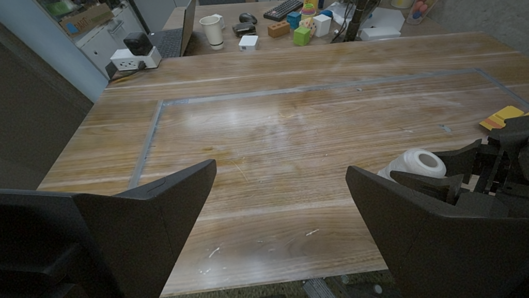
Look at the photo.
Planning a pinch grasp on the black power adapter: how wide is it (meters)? Around 0.078 meters, I'd say.
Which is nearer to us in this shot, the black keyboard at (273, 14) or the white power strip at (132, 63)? The white power strip sits closer.
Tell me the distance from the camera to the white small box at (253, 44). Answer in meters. Looks like 0.743 meters.
